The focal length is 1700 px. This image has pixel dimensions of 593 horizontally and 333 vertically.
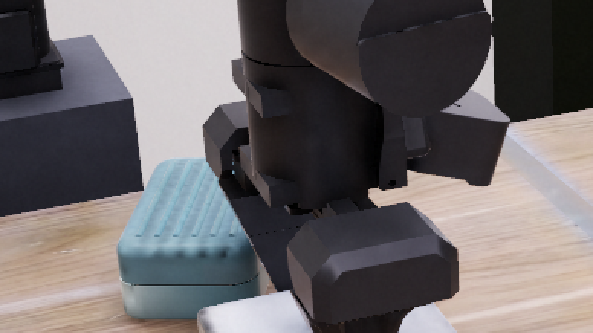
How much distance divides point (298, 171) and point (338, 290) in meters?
0.073

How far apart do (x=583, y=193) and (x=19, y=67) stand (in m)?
0.405

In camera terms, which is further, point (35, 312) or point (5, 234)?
point (5, 234)

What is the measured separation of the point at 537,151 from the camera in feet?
3.329

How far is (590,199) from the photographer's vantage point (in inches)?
37.43

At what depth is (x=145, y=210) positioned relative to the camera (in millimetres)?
878

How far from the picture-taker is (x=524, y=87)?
2.002m

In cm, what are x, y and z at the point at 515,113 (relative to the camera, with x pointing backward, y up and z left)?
(-204.5, 6.3, -26.4)

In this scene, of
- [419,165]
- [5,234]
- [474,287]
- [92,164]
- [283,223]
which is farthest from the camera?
[92,164]

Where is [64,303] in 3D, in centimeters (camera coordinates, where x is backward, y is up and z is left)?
(-88.2, -7.1, 11.9)

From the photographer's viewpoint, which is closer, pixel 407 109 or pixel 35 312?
pixel 407 109

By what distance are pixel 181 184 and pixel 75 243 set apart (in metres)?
0.082

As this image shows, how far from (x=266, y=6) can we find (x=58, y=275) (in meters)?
0.276

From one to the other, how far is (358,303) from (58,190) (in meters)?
0.522

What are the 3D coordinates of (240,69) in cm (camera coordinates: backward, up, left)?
(-73.0, 4.2, 2.4)

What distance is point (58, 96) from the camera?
1156mm

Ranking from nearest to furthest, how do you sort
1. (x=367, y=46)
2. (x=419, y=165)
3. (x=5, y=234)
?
(x=367, y=46) → (x=419, y=165) → (x=5, y=234)

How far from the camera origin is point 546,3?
6.227 feet

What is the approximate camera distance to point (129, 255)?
843mm

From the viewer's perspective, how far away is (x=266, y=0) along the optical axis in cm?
69.1

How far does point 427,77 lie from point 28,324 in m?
0.316

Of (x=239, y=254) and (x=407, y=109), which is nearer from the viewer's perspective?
(x=407, y=109)

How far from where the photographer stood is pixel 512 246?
90.5 centimetres
